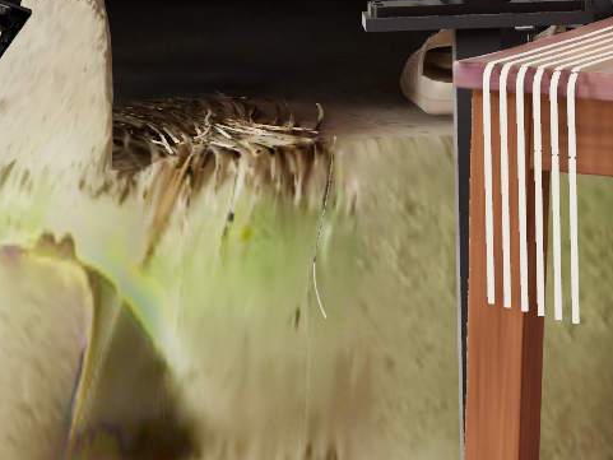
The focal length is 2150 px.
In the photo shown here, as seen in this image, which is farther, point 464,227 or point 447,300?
point 447,300

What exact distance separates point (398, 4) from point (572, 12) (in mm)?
162

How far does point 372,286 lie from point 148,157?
0.264 metres

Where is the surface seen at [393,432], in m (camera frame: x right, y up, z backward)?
(0.089, -0.208, -2.212)

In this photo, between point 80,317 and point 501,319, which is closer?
point 501,319

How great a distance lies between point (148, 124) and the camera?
2.254 metres

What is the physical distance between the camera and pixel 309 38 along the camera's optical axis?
3205 millimetres

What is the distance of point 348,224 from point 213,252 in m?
0.139

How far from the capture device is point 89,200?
7.101 ft

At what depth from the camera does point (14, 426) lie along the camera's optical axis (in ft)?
7.206

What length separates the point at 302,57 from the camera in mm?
2918

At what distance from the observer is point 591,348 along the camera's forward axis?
2.203 m

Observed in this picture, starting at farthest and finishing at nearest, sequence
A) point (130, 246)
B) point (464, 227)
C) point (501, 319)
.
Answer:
1. point (130, 246)
2. point (464, 227)
3. point (501, 319)

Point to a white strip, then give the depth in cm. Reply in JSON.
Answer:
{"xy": [521, 189], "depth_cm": 158.1}

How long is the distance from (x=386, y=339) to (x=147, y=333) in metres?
0.244

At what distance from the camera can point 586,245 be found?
2186 millimetres

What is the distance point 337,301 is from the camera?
7.186 ft

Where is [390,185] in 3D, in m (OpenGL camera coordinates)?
(0.085, 0.045, -2.174)
